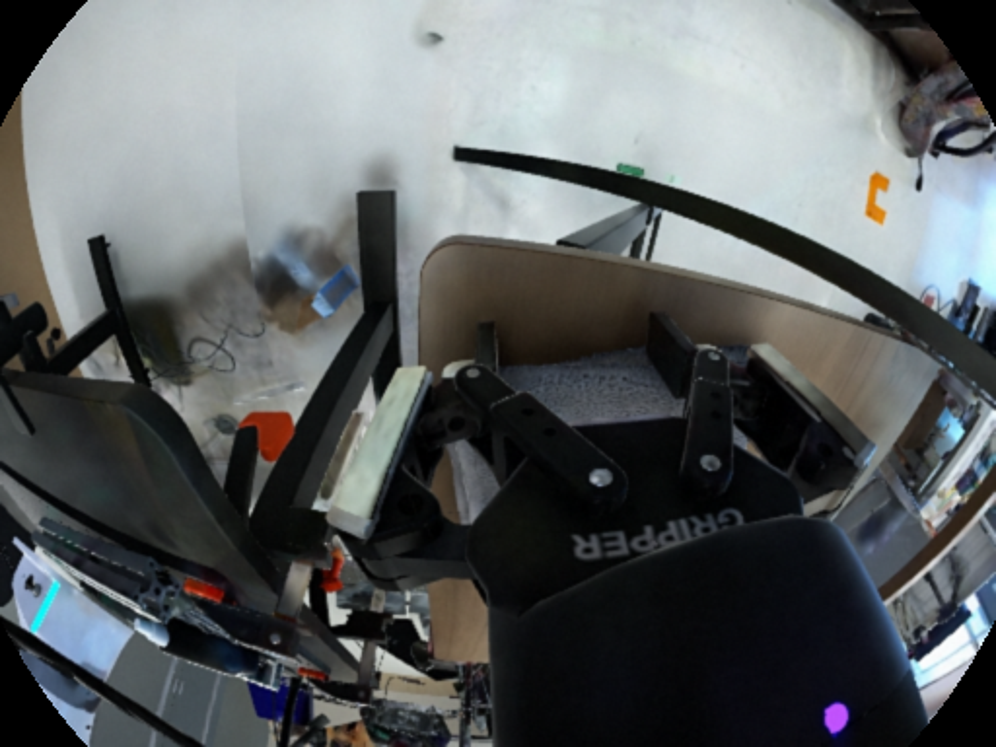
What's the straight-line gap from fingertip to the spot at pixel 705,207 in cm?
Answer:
around 31 cm
